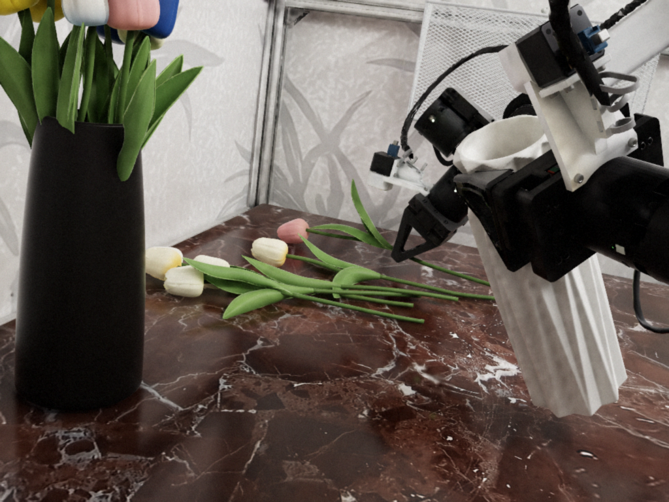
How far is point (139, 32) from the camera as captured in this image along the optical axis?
0.472 meters

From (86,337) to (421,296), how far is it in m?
0.455

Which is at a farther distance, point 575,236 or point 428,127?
point 428,127

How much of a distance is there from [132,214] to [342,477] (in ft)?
0.785

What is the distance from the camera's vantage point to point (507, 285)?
0.494m

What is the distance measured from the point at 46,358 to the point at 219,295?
28.7 cm

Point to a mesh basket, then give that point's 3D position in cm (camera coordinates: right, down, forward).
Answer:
[543, 12], at (31.6, -35.9, 101.8)

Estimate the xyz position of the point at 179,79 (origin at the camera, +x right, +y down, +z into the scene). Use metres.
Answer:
(-0.118, -0.130, 0.512)

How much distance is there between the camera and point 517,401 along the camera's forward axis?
2.032ft

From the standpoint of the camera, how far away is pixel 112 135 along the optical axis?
46.1cm

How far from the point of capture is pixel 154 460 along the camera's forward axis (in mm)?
461

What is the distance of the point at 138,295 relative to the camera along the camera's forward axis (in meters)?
0.511

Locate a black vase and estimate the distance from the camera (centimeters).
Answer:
[71,356], 48.6 centimeters

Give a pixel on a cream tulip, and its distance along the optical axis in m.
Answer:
[279, 248], 0.869 m

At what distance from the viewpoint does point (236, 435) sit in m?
0.503

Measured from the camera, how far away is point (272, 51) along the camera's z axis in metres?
1.178

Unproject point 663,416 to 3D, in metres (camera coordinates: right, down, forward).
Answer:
(0.307, 0.154, 0.629)

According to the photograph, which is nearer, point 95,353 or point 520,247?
point 520,247

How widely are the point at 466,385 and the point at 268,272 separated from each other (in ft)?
0.894

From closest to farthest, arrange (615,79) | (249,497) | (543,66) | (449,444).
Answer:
1. (543,66)
2. (249,497)
3. (449,444)
4. (615,79)
